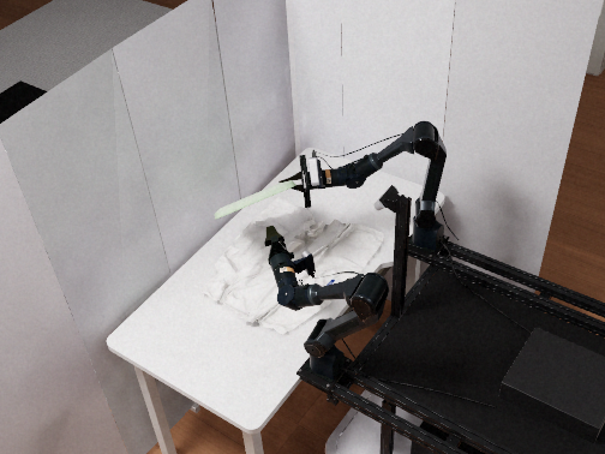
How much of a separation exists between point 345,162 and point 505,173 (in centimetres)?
60.7

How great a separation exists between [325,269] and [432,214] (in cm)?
39.5

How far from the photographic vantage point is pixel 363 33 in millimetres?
2591

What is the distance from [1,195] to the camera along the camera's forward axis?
1.86m

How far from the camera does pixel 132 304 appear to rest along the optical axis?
2474mm

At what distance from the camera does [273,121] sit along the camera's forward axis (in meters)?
2.85

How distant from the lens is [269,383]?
87.46 inches

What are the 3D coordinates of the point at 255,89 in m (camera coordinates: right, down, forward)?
(-0.166, -0.478, 2.659)

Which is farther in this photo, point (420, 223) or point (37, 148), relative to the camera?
point (420, 223)

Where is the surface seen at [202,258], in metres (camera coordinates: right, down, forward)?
(-0.346, 0.110, 2.616)

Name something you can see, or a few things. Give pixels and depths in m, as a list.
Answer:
- green tray (282, 186): 2.218 m

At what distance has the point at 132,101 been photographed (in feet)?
7.02

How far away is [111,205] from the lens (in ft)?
7.28

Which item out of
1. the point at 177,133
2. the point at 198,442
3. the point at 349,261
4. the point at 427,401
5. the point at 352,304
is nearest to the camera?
the point at 352,304

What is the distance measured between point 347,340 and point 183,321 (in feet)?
3.46

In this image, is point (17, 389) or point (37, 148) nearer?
point (37, 148)

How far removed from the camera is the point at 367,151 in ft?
9.57

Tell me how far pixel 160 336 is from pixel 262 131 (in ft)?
2.85
